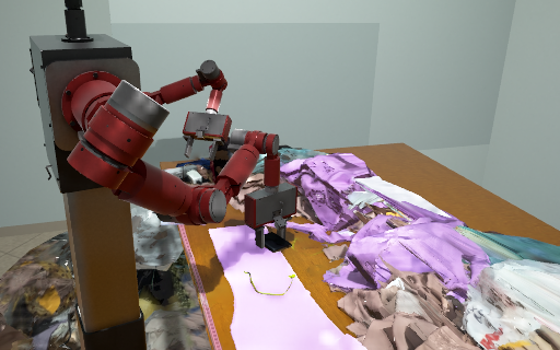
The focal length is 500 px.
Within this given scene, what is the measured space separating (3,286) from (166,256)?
0.713 meters

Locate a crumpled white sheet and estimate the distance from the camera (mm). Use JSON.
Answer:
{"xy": [514, 316], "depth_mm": 954}

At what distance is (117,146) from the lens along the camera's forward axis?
83.3cm

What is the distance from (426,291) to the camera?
3.604 ft

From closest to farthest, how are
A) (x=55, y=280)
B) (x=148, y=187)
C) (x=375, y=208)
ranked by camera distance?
(x=148, y=187) < (x=375, y=208) < (x=55, y=280)

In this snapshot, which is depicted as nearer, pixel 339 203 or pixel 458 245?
pixel 458 245

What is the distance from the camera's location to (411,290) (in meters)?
1.092

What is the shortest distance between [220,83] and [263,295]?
32.16 inches

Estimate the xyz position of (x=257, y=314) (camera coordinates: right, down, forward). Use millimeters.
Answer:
(-51, 317, 1138)

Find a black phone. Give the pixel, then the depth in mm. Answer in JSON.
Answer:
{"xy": [281, 243], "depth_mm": 1381}

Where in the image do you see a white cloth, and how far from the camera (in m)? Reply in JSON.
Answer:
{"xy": [386, 186], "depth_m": 1.514}

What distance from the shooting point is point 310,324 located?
1106 millimetres

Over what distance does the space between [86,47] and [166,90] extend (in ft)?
2.169

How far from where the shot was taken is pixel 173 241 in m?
2.303

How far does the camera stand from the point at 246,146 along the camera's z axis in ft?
4.096

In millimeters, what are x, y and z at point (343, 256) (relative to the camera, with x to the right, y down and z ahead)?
(178, 226, 1392)

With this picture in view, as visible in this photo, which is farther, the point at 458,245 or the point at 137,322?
the point at 137,322

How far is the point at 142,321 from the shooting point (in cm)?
141.5

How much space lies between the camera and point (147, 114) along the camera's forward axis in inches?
33.19

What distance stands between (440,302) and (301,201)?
25.88 inches
